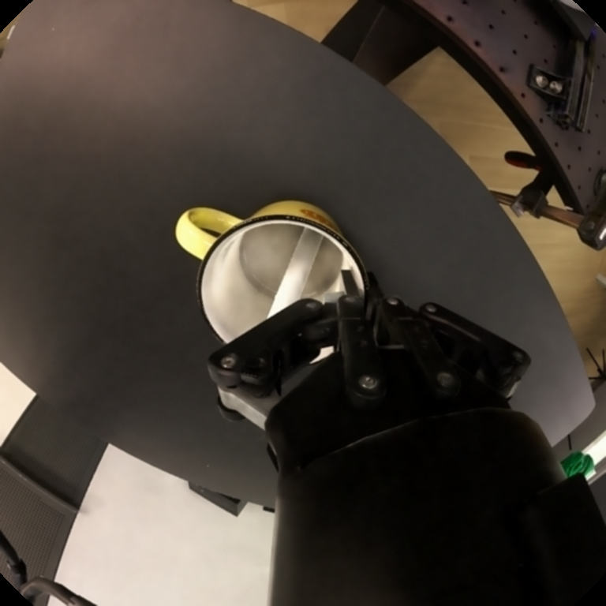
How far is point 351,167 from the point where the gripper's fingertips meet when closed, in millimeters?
92

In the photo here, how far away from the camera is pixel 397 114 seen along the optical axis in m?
0.168

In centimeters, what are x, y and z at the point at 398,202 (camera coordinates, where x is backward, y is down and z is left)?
(-20.4, -8.0, -7.5)

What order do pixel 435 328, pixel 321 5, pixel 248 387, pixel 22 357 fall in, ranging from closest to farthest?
1. pixel 248 387
2. pixel 435 328
3. pixel 22 357
4. pixel 321 5

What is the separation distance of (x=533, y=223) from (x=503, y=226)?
111.3 centimetres

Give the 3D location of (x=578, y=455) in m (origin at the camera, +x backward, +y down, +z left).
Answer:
(-0.662, 0.675, -1.219)

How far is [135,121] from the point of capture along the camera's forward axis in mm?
167

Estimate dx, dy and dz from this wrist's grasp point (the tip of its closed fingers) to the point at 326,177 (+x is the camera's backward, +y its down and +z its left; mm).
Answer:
(-23, -84, 15)

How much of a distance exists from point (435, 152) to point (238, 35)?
17.8cm

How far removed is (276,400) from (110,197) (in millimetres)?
237

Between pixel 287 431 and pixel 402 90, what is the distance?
102.9 centimetres

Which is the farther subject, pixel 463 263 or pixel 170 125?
pixel 463 263

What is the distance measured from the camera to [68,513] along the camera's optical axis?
0.439 metres

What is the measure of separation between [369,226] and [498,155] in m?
1.022

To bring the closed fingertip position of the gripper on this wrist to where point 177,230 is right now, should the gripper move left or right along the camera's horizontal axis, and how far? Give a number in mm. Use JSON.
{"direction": "left", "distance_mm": 106}

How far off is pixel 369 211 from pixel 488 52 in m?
0.184

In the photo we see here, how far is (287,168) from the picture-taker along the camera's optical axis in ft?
0.633

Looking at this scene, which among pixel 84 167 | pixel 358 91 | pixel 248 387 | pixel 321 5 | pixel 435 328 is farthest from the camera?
pixel 321 5

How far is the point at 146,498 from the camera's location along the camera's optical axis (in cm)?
65.8

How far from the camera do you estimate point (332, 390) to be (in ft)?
0.270

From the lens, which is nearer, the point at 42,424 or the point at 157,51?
the point at 157,51

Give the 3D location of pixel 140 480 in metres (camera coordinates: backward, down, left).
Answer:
(-0.691, 0.595, 0.542)

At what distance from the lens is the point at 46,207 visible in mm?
197

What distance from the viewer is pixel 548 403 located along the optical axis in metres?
0.351

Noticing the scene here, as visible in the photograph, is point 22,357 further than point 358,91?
Yes

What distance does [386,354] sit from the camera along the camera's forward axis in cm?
9.7

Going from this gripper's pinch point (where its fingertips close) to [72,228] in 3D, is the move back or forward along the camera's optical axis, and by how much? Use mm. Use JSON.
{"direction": "forward", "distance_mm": 38}
